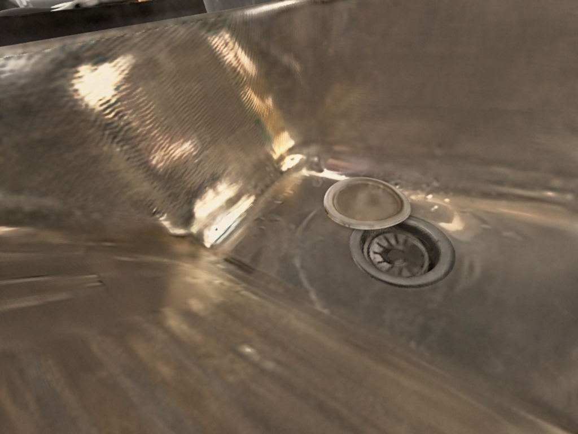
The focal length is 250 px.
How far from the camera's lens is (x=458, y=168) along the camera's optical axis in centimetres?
29.0

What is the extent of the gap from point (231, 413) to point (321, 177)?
30.3 cm

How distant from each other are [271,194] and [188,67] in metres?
0.168

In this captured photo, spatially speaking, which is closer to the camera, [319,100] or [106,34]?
[106,34]

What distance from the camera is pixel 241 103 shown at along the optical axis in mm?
298

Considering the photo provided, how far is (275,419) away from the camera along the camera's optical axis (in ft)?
0.288

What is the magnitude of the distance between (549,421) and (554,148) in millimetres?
237

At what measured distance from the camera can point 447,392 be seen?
0.136m

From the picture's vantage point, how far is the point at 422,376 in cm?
14.5

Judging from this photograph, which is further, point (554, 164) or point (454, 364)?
point (554, 164)

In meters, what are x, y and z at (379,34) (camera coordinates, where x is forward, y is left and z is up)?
(0.259, -0.096, 0.193)

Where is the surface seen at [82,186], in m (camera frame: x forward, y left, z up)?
(0.188, 0.158, 0.024)

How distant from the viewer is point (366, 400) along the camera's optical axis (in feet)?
0.366

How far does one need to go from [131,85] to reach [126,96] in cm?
1.1

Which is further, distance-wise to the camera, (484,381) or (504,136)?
(504,136)

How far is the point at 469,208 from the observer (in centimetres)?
26.8

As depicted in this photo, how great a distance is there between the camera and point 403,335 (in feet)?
0.593
